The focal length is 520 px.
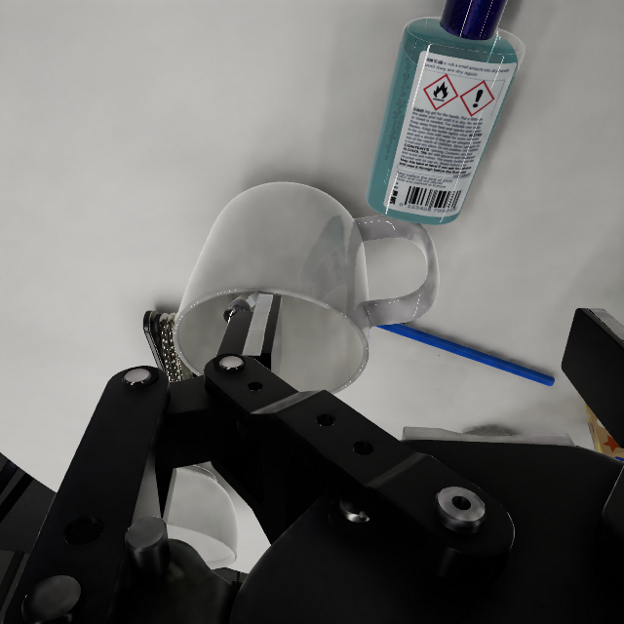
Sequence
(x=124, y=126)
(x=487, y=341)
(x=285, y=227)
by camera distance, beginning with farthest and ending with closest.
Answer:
(x=487, y=341)
(x=124, y=126)
(x=285, y=227)

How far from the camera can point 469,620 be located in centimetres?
6.4

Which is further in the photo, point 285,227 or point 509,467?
point 285,227

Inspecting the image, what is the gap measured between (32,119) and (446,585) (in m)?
0.295

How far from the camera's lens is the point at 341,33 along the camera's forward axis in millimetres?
228

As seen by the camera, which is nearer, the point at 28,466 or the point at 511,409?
the point at 511,409

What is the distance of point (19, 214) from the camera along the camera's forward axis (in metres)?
0.324

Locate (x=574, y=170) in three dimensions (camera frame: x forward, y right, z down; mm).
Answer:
(268, 135, -73)

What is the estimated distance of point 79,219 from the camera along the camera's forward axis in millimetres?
323

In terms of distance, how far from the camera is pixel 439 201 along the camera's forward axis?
251 millimetres

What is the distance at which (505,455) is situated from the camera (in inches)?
3.58

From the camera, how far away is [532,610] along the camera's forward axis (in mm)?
66

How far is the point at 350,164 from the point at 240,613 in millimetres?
243

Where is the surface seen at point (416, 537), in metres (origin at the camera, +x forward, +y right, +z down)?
(0.068, 0.014, 0.030)

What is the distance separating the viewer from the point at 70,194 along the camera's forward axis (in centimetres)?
30.8

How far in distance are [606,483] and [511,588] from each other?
0.029 m

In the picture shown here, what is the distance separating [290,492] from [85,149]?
256 mm
